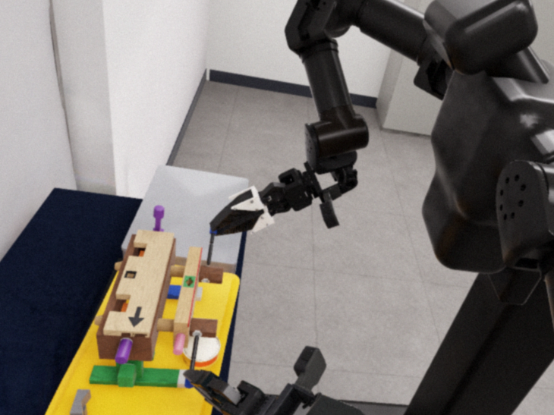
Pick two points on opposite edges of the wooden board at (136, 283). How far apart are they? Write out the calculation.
Actual span ≈ 7.6 cm
Edges: (120, 279), (160, 289)
Apparent span = √((160 - 120)² + (289 - 279)²) = 41 px
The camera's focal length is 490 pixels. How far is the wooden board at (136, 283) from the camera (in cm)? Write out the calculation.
Distance = focal length × actual span / apparent span = 490 × 7.6 / 41 = 90.8 cm
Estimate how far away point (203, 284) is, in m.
1.139
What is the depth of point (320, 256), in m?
2.642
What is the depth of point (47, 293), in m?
1.180
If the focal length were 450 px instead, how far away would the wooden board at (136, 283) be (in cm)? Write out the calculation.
Distance = focal length × actual span / apparent span = 450 × 7.6 / 41 = 83.4 cm
